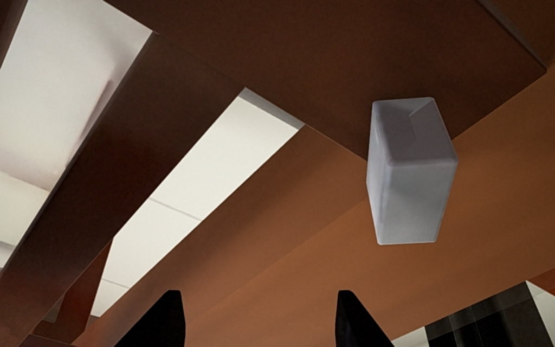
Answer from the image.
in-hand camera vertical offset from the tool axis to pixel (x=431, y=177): 2.8 cm up
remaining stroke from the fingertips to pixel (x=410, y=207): 1.7 cm
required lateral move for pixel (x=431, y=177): right
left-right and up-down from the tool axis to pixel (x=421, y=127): 4.0 cm to the right; 3.7 cm up
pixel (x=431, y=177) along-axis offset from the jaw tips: 1.4 cm
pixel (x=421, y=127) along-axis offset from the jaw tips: 2.4 cm
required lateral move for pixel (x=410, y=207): right
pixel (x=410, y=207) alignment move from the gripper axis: 3.8 cm to the right; 1.8 cm up
